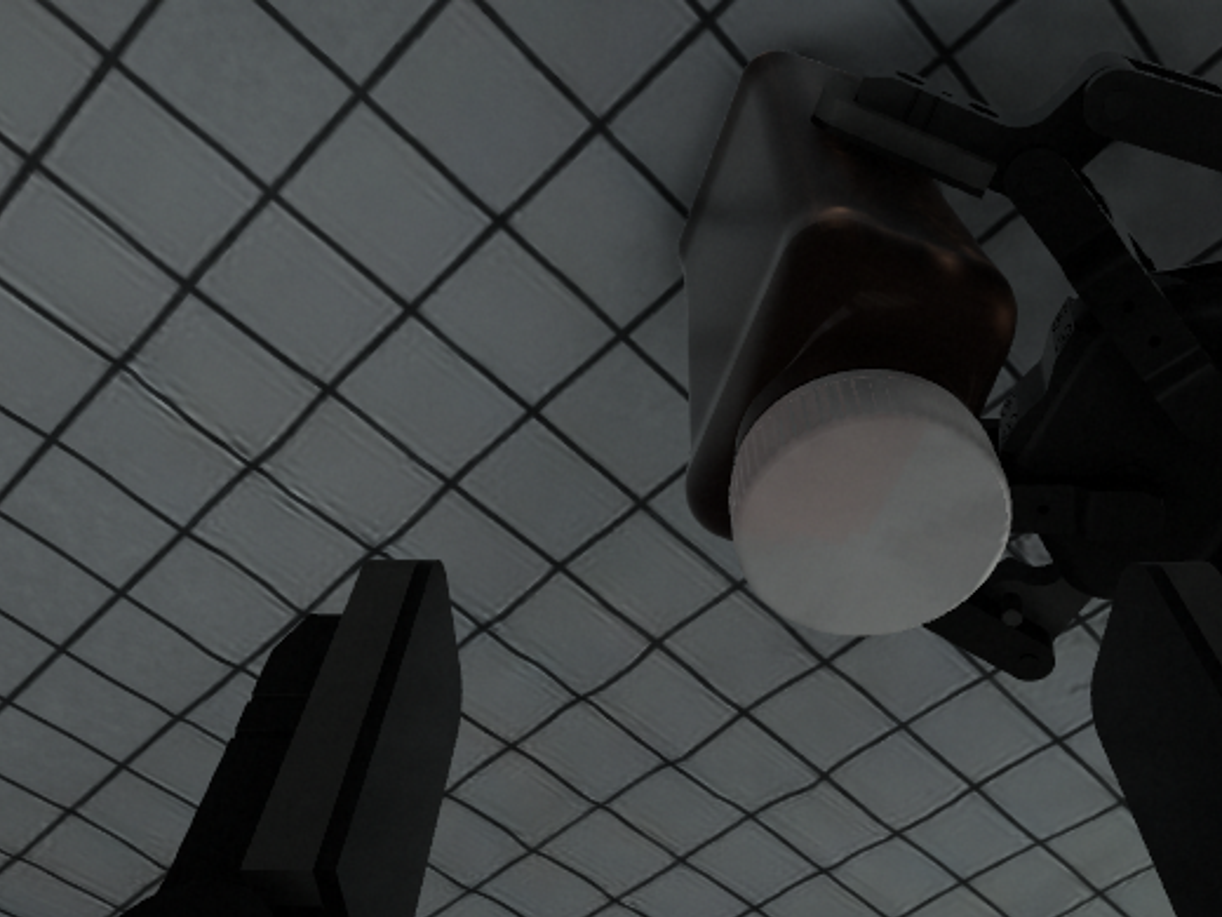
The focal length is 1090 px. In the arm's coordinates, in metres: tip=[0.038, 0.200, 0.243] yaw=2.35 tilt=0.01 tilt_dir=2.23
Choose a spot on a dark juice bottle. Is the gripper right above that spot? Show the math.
Dark juice bottle: pixel (847, 288)
Spot straight below the gripper: (709, 95)
Offset right in the image ≈ 0.017 m
Offset up in the image ≈ 0.006 m (measured parallel to the ground, though from here the point appears below the landing spot)
Image right, in the arm's axes = (cos(yaw), sin(yaw)) = (cos(2.35), sin(2.35)) = (-0.703, 0.711)
Image up, in the arm's axes = (-sin(yaw), cos(yaw)) = (-0.711, -0.703)
Move = offset right × image right + offset up × image up = 0.017 × (-0.703, 0.711) + 0.006 × (-0.711, -0.703) = (-0.016, 0.008) m
New position = tip + move = (0.038, 0.200) + (-0.016, 0.008) = (0.022, 0.208) m
Distance to move = √((-0.016)² + 0.008²) = 0.018 m
Lined up (within 0.02 m)? 0.018 < 0.02, so yes
